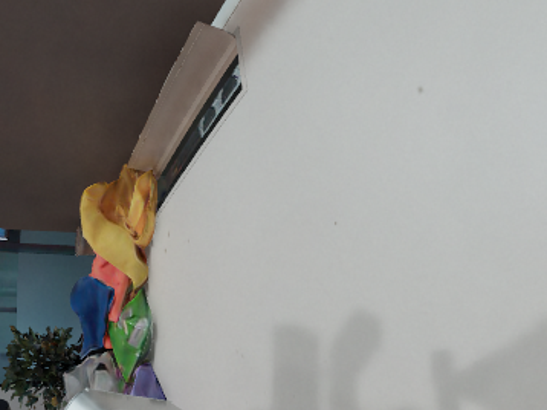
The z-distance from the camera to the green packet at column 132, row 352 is 68 centimetres.
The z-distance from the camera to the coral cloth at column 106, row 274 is 77 centimetres.
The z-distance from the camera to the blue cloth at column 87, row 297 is 76 centimetres.
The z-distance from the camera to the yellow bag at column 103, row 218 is 75 centimetres.
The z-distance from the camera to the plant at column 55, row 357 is 81 centimetres.
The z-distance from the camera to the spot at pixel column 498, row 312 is 19 centimetres.
